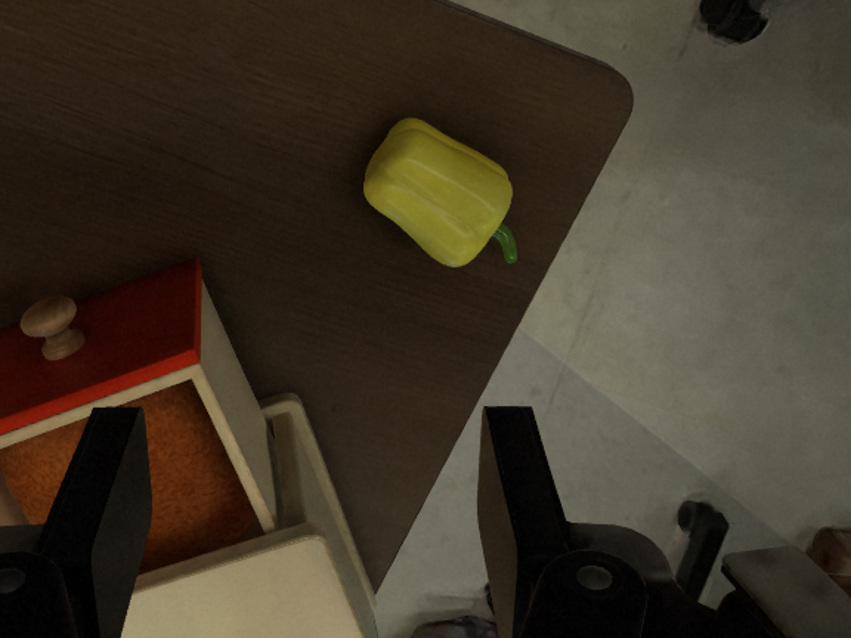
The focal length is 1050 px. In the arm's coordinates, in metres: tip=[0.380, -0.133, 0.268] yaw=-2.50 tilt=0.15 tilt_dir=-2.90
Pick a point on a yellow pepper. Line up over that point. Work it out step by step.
Yellow pepper: at (454, 210)
Where the gripper would land: (232, 12)
Gap right in the image ≈ 0.085 m
Gap up in the image ≈ -0.073 m
Image right, in the arm's axes = (cos(yaw), sin(yaw)) = (cos(-2.50), sin(-2.50)) = (-0.801, -0.598)
Image up, in the arm's axes = (-sin(yaw), cos(yaw)) = (0.598, -0.801)
Move = gap right · image right + gap up · image up = 0.085 · (-0.801, -0.598) + (-0.073) · (0.598, -0.801) = (-0.112, 0.008) m
New position = tip + move = (0.380, -0.133) + (-0.112, 0.008) = (0.268, -0.125) m
Distance to move = √((-0.112)² + 0.008²) = 0.112 m
Lined up before the move (within 0.02 m)? 0.112 ≥ 0.02, so no
